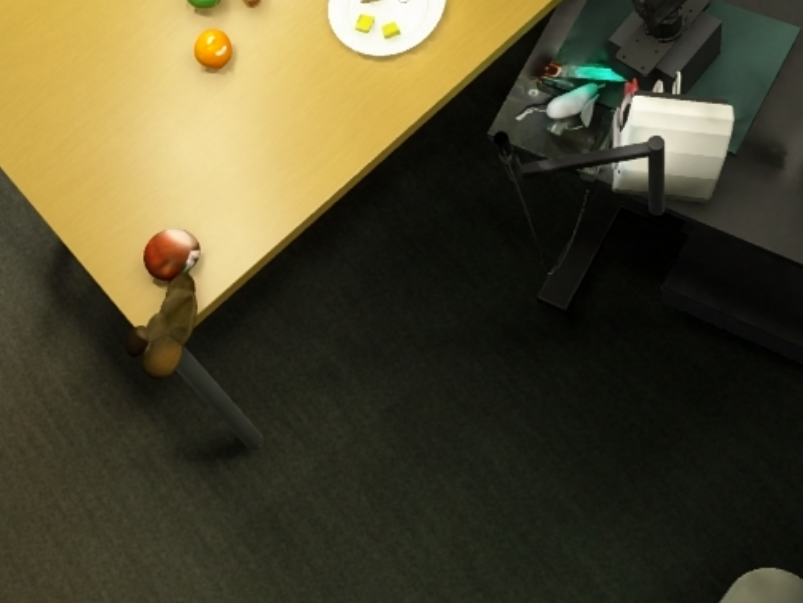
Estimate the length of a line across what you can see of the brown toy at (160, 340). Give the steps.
Actual size ≈ 15.2 cm
Edge pixels: (142, 364), (195, 298)
Apparent size = sqrt((195 - 142)^2 + (364 - 298)^2) = 85 px
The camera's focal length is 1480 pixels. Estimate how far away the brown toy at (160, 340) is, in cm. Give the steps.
Distance = focal length * actual size / apparent size = 1480 * 15.2 / 85 = 264.7 cm
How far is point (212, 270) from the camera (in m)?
2.720
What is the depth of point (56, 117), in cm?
296.6
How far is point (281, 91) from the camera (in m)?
2.845
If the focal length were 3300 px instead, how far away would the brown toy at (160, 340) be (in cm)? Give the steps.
Distance = focal length * actual size / apparent size = 3300 * 15.2 / 85 = 590.1 cm
